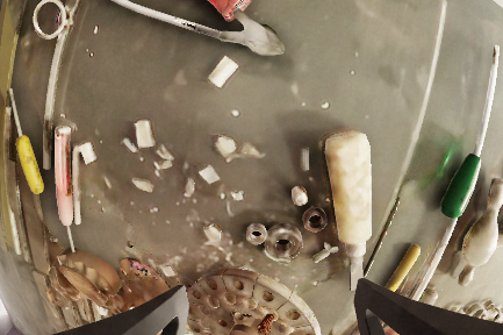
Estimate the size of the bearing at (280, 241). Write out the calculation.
Physical size: about 2.9 cm
Edges: (264, 241), (301, 241)
Size in pixels = 301 - 264 = 37 px
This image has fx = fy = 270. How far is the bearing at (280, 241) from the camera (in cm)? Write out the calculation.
Distance from the camera = focal length * physical size / size in pixels = 270 * 2.9 / 37 = 21.2 cm
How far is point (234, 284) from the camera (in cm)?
20.5
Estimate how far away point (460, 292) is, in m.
0.251
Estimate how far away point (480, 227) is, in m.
0.196
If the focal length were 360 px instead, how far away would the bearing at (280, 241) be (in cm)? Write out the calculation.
Distance from the camera = focal length * physical size / size in pixels = 360 * 2.9 / 37 = 28.2 cm
